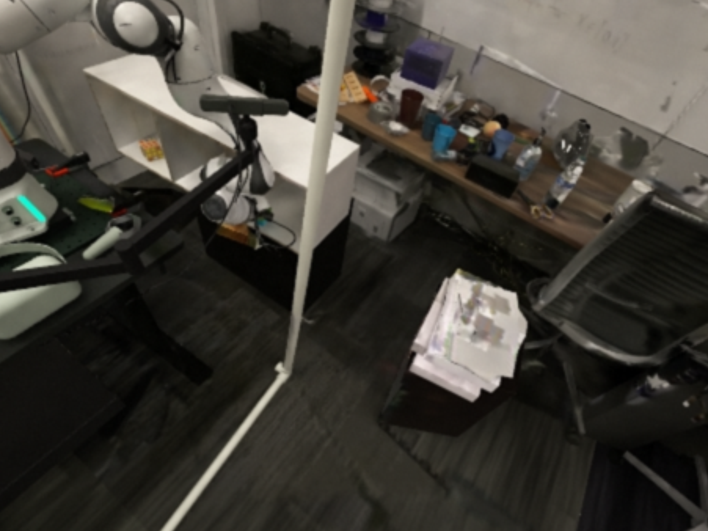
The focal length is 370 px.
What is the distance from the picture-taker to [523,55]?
153.8 centimetres

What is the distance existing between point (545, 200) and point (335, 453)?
1.23 m

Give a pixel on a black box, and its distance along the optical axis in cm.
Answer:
(501, 175), 125.8 cm

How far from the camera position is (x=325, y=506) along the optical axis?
1308mm

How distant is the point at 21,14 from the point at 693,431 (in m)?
2.36

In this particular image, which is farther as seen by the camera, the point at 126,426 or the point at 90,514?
the point at 126,426

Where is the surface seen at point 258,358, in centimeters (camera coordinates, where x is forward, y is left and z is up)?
(161.7, 40.2, -40.3)

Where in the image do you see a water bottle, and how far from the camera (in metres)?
(570, 181), 1.208 metres

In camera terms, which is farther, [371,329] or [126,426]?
[371,329]

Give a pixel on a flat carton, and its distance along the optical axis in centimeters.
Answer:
[467,373], 97.4 centimeters

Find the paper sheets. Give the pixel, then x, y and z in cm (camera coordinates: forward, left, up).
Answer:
[498, 324], at (105.1, -42.7, -17.2)

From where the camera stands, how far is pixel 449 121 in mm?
1550

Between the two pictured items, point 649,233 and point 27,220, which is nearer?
point 27,220

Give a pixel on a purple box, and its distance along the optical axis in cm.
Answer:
(429, 73), 140.5 cm

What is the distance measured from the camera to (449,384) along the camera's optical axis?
105.2cm

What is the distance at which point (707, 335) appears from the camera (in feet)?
3.46

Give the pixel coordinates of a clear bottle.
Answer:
(531, 156)

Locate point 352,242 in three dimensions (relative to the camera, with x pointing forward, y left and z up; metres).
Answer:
(2.117, -0.004, 0.130)

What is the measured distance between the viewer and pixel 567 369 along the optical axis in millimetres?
1613

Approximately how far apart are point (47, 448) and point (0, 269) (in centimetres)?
65.2

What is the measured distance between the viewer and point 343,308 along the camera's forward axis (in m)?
1.83

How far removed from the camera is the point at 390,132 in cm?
144.6

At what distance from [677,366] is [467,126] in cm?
117.5
